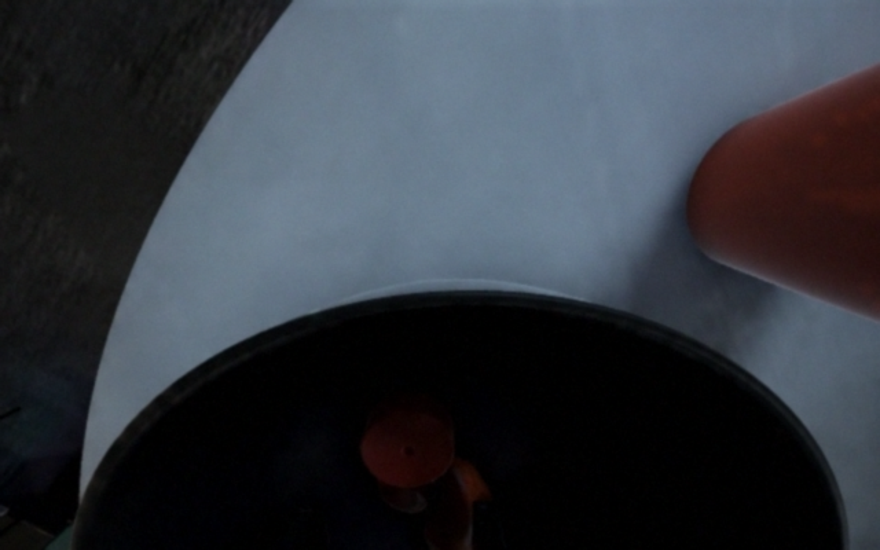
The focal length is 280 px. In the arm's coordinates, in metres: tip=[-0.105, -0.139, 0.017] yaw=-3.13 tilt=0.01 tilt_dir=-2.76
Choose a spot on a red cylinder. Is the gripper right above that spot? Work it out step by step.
Red cylinder: pixel (398, 446)
Where the gripper would land: (407, 442)
Gap right in the image ≈ -0.003 m
Gap up in the image ≈ -0.002 m
Image right, in the arm's axes = (cos(yaw), sin(yaw)) = (cos(-3.13), sin(-3.13)) = (-1.000, -0.012)
Image up, in the arm's axes = (-sin(yaw), cos(yaw)) = (0.012, -1.000)
Move = gap right × image right + gap up × image up = -0.003 × (-1.000, -0.012) + (-0.002) × (0.012, -1.000) = (0.003, 0.002) m
Goal = tip + move = (-0.105, -0.139) + (0.003, 0.002) = (-0.102, -0.137) m
Distance to move = √(0.003² + 0.002²) = 0.004 m
Lined up (within 0.02 m)? 0.004 < 0.02, so yes
